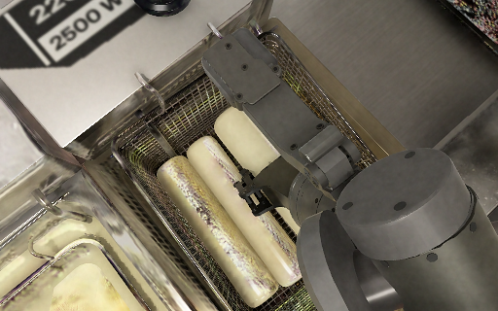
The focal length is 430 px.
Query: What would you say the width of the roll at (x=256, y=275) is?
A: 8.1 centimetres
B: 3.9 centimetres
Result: B
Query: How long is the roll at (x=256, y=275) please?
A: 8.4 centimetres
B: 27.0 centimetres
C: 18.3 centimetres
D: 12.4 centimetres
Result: C
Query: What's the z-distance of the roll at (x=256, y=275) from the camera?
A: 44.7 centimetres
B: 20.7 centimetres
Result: A
